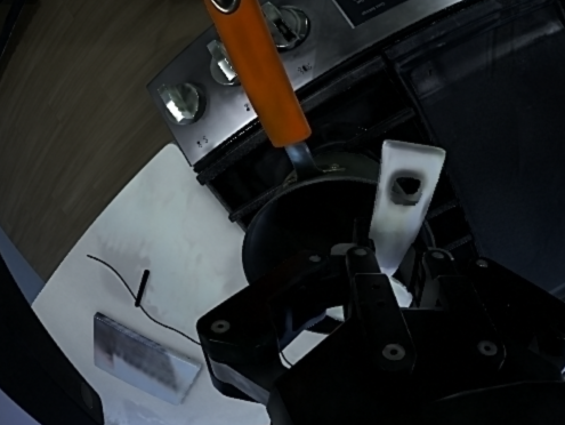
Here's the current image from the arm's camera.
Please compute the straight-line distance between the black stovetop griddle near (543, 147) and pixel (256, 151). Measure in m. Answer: 0.358 m
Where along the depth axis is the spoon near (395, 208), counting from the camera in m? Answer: 0.119 m
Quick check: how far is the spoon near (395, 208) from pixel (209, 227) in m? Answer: 0.355 m
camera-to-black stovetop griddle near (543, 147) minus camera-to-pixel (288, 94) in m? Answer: 0.102 m
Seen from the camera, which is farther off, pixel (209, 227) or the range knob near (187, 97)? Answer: pixel (209, 227)
